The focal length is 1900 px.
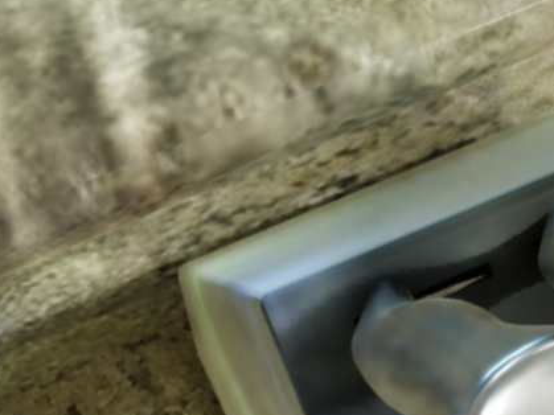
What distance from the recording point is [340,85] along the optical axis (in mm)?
553

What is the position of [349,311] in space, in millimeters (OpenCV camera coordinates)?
(15, 21, 389)

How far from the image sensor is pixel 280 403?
42.7cm

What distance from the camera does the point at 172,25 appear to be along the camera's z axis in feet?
1.844

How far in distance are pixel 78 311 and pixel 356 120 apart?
115 mm

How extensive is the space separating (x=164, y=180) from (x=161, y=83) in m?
0.028

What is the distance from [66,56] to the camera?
560 millimetres

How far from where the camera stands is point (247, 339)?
440mm

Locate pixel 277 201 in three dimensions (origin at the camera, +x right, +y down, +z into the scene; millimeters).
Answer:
(0, -2, 607)

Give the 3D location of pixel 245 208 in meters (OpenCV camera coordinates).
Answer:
(-0.010, 0.000, 0.602)

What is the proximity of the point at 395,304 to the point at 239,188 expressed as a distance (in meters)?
0.223

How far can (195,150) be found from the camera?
0.548 meters

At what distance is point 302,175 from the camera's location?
60.0 cm

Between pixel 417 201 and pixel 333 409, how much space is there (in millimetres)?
84

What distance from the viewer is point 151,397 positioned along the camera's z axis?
62.7 cm

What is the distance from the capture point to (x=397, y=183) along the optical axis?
21.53 inches

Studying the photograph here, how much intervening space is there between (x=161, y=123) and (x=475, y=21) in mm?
97
